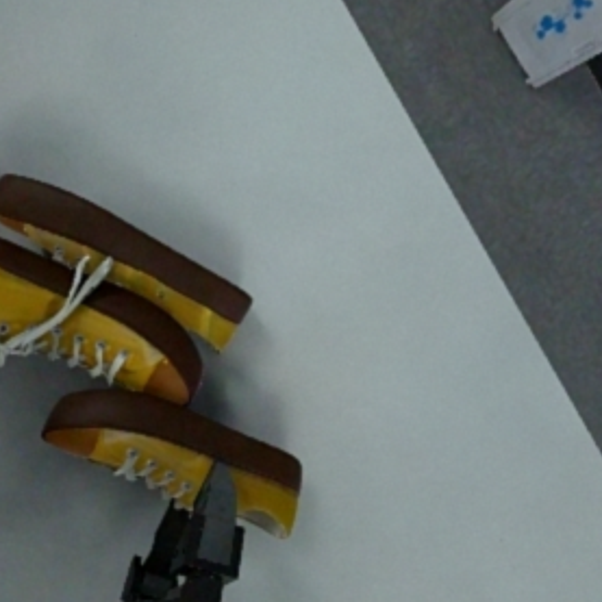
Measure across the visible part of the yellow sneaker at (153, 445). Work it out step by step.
Physical span ≈ 22.5 cm
Edge pixels: (56, 402), (297, 509)
Span in pixels = √((297 - 56)² + (509 - 402)²) = 264 px
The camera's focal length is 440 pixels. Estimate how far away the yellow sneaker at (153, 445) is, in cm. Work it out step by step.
Distance = focal length · physical span / span in pixels = 440 · 22.5 / 264 = 37.5 cm
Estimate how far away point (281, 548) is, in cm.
46.0
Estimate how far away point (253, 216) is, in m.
0.471
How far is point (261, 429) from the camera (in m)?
0.461
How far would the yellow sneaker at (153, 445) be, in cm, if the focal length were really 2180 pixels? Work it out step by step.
Distance = focal length · physical span / span in pixels = 2180 · 22.5 / 264 = 185.8 cm
